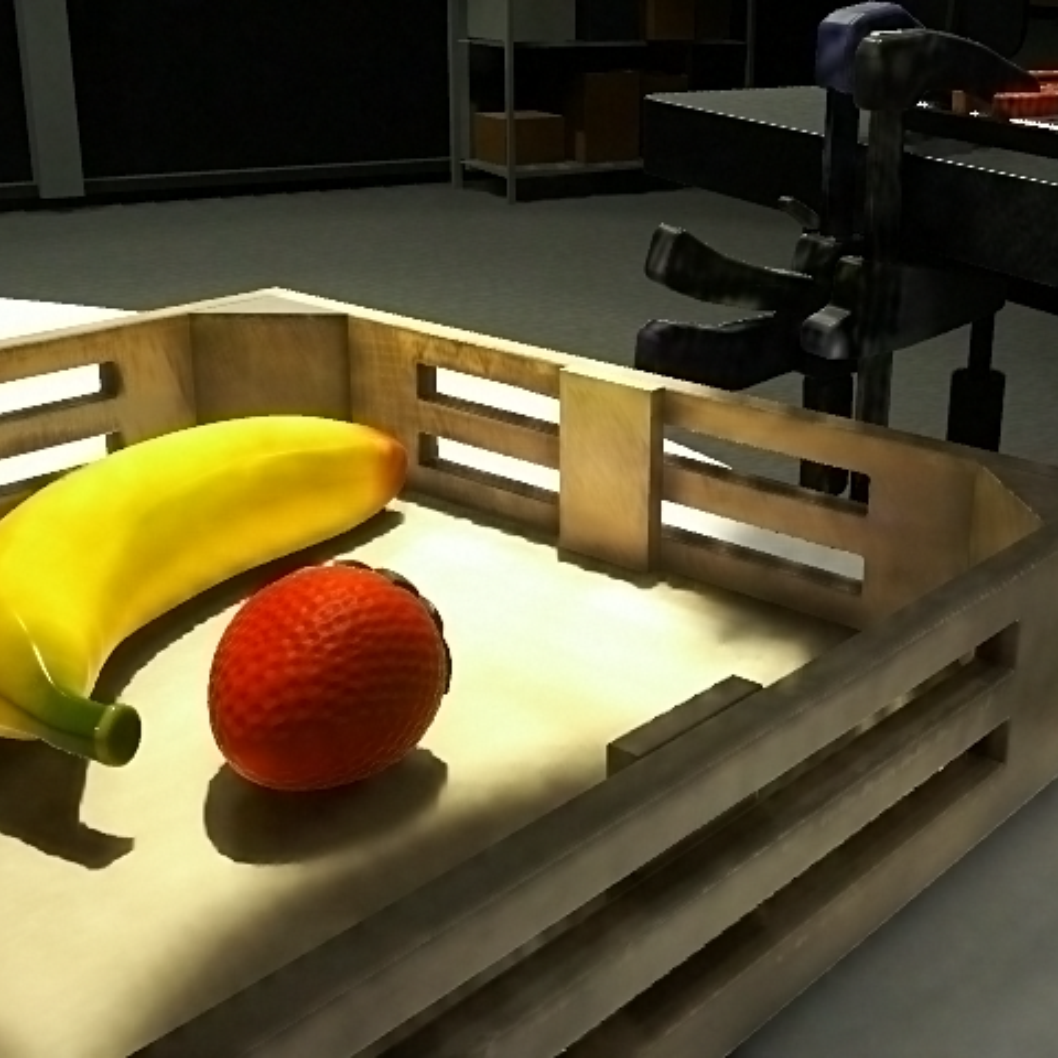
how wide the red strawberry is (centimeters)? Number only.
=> 4.5
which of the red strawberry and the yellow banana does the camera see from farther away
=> yellow banana
